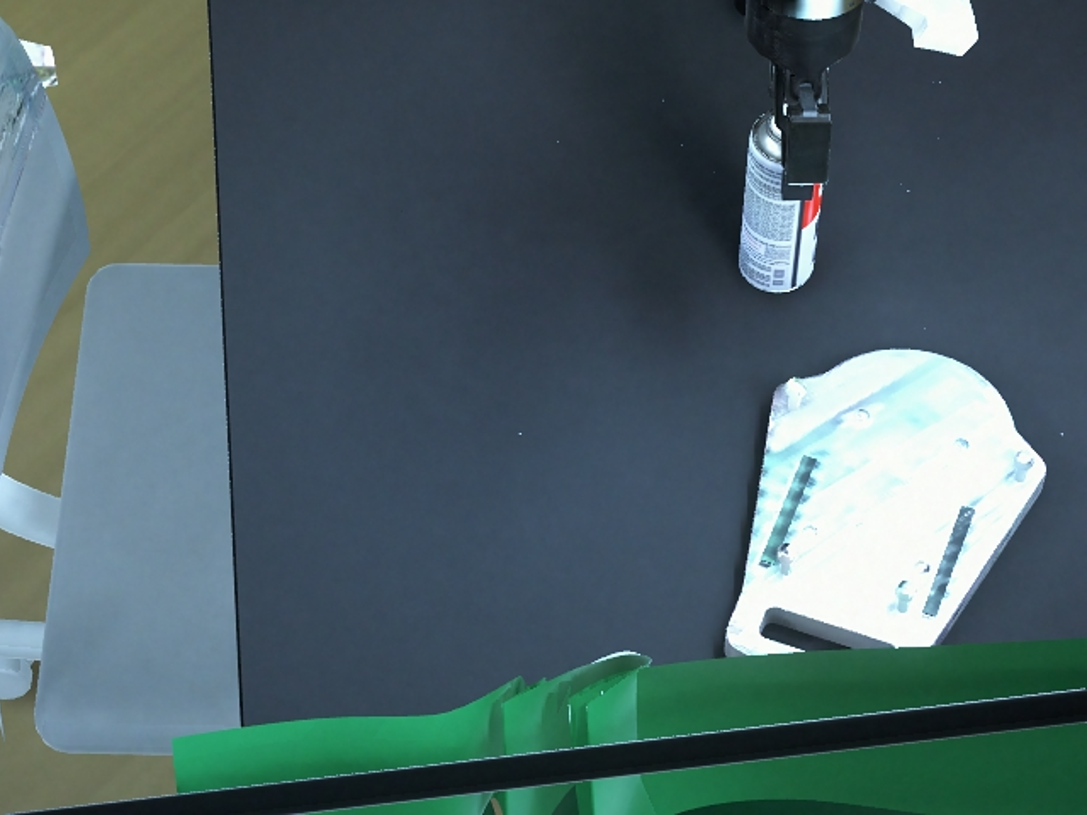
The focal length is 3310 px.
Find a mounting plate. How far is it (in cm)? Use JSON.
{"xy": [931, 455], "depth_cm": 222.2}
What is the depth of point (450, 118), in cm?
243.6
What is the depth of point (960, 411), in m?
2.243
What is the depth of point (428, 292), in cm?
233.9
